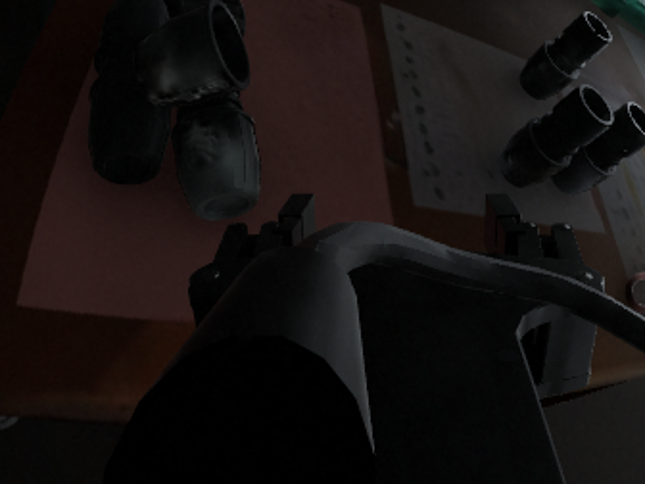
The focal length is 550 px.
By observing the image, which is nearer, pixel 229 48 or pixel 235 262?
pixel 235 262

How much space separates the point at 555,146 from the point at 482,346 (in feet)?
1.087

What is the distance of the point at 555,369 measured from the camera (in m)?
0.105

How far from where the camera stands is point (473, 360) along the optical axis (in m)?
0.083

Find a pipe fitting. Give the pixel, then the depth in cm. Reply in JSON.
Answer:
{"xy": [217, 166], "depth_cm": 26.4}

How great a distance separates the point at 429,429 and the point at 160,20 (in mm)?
282

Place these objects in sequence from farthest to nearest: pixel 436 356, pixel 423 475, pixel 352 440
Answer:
pixel 436 356
pixel 423 475
pixel 352 440

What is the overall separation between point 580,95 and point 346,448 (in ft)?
1.264

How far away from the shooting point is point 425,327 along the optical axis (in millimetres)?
94

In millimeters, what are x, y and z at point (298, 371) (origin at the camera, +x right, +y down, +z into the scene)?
(-1, 5, 20)

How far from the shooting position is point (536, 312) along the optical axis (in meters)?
0.097

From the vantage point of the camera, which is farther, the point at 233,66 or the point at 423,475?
the point at 233,66

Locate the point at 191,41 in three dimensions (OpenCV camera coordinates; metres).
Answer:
(-0.061, -0.087, 0.230)

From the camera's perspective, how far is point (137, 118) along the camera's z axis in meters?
0.253

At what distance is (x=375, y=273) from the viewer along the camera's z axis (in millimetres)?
115

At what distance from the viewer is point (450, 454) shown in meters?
0.065

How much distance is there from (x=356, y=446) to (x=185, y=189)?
267mm

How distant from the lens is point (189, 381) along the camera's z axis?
0.022 meters
